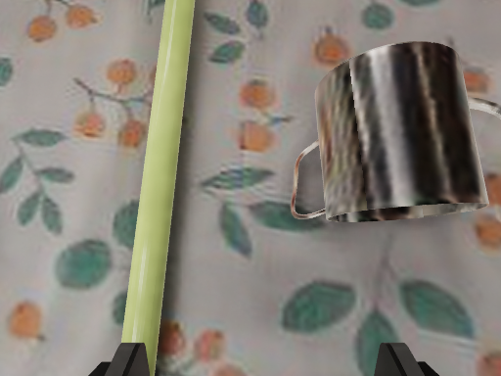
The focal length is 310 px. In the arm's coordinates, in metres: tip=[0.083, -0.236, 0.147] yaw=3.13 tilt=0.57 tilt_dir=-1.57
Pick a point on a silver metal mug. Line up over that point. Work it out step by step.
Silver metal mug: at (413, 100)
Where the gripper would land: (258, 312)
Gap right in the picture ~ 0.065 m
Gap up in the picture ~ 0.097 m
Picture right, in the arm's axes = (cos(yaw), sin(yaw)) = (cos(3.13), sin(3.13)) = (-1.000, 0.012)
Picture up, in the arm's axes = (-sin(yaw), cos(yaw)) = (-0.012, -1.000)
Move = gap right * picture right + gap up * picture up = 0.065 * (-1.000, 0.012) + 0.097 * (-0.012, -1.000) = (-0.066, -0.096) m
Goal = tip + move = (0.083, -0.236) + (-0.066, -0.096) = (0.017, -0.332) m
Length of the move = sqrt((-0.066)**2 + (-0.096)**2) = 0.116 m
Lined up to begin with (within 0.02 m)? 0.116 >= 0.02, so no
